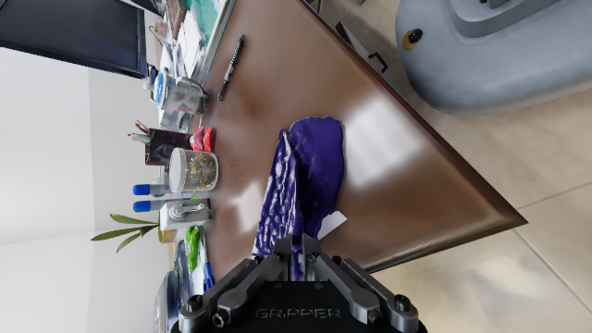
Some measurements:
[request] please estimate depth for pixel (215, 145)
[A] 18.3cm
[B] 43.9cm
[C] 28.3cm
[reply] [B]
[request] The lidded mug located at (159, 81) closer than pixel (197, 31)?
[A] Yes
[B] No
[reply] [A]
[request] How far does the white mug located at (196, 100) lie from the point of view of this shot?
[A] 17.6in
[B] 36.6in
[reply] [A]
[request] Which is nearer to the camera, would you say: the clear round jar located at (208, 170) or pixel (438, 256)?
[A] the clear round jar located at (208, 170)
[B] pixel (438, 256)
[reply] [A]
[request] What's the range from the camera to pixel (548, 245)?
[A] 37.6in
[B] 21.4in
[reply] [B]
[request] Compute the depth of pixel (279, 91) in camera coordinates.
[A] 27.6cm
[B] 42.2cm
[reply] [A]
